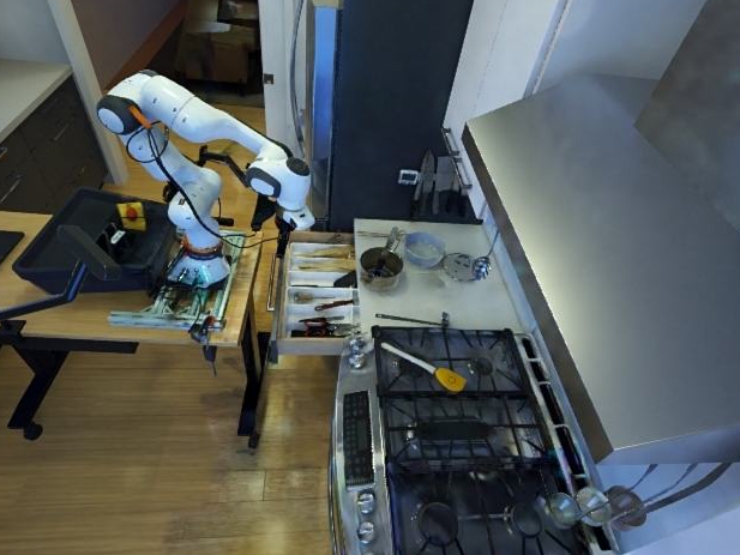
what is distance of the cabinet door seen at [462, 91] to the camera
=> 1.46 m
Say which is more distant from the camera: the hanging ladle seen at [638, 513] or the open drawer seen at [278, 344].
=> The open drawer
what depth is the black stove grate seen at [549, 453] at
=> 1.27 m
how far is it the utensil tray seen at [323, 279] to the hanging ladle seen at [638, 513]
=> 1.41 m
